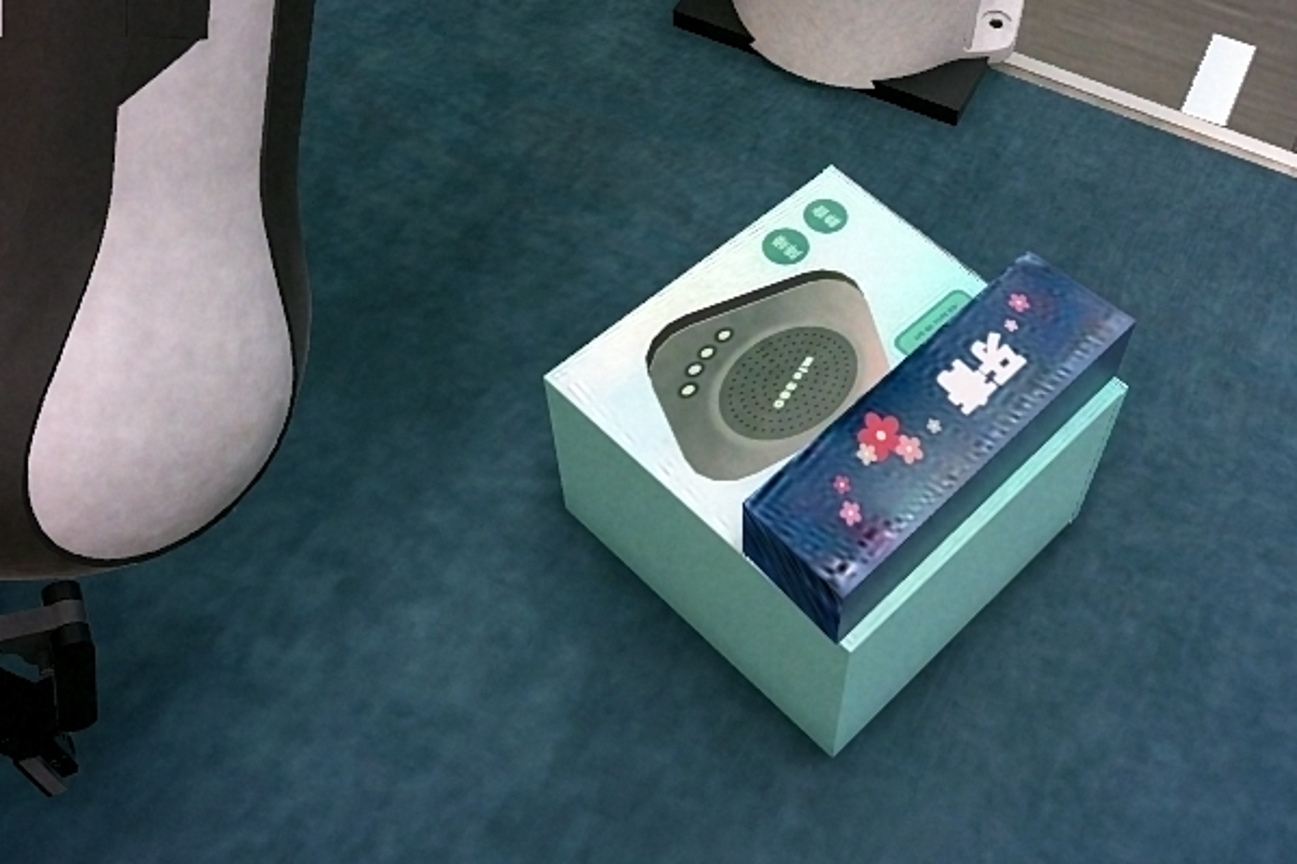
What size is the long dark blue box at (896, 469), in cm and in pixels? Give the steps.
Actual size ≈ 16.3 cm
Endpoints: (776, 586), (1085, 288)
Apparent size = √((1085 - 776)² + (586 - 288)²) = 429 px
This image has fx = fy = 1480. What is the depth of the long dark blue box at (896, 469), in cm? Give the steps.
Distance from the camera = focal length × actual size / apparent size = 1480 × 16.3 / 429 = 56.2 cm
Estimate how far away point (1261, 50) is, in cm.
194.5
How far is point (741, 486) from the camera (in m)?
0.54
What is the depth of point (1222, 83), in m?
0.88
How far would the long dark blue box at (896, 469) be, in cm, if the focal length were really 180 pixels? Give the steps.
Distance from the camera = focal length × actual size / apparent size = 180 × 16.3 / 429 = 6.8 cm
